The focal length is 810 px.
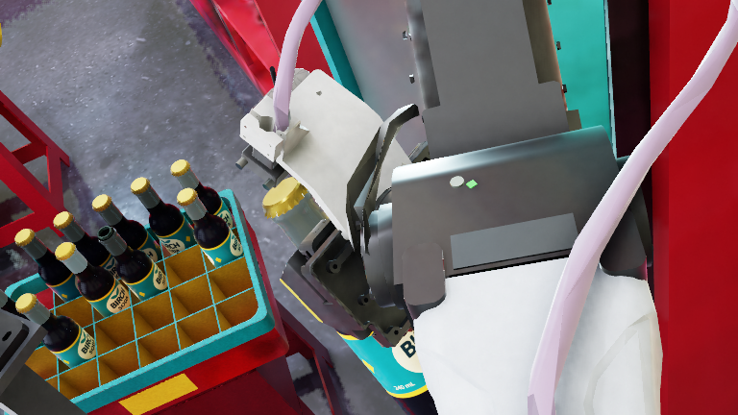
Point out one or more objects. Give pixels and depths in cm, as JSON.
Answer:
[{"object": "red stool", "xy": [27, 190], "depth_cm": 208.0}, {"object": "dark glass bottle", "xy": [97, 285], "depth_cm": 117.4}]

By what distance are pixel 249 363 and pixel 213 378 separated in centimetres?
5.5

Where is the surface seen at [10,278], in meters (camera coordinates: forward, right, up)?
(2.155, -0.960, -0.189)

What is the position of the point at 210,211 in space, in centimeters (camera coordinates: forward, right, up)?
(122.4, -24.0, -0.7)

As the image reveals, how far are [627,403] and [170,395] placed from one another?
41.99 inches

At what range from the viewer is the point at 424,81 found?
0.323 m

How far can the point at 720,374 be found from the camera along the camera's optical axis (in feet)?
2.704

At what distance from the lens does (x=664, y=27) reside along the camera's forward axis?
17.69 inches

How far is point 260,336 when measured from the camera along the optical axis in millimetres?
1138

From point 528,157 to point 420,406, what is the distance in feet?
0.994

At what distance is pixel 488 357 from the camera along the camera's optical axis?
7.79 inches

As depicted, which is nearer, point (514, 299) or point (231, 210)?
point (514, 299)

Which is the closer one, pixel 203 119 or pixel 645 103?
pixel 645 103

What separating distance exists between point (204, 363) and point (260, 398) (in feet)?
0.456

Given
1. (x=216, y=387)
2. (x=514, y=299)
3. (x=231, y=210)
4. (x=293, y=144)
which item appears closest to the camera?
(x=514, y=299)

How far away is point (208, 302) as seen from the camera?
1.253 meters

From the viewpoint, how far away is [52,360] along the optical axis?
4.049ft

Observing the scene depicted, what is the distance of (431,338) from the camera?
207 millimetres
